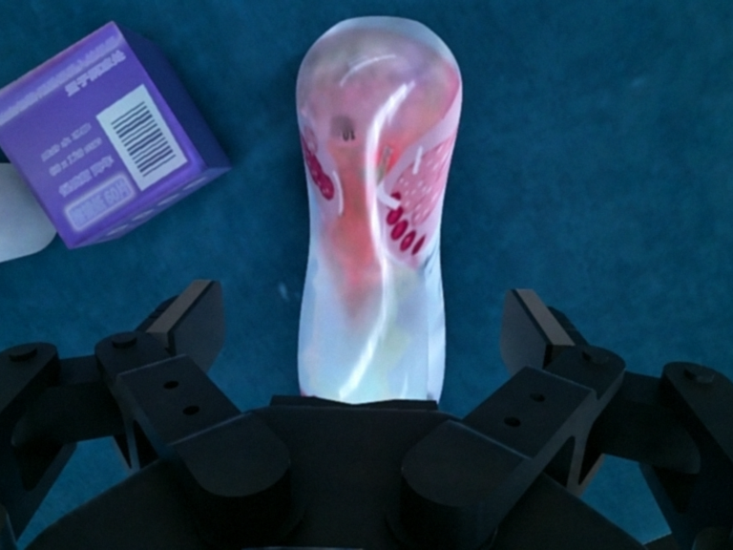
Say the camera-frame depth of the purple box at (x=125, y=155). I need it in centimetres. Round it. 21 centimetres.
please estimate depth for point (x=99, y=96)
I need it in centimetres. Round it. 20 centimetres.
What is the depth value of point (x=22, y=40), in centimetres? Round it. 24 centimetres.
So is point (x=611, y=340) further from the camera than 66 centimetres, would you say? Nope.
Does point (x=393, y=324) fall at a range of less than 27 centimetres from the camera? Yep.
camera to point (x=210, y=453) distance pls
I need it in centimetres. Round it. 7 centimetres.
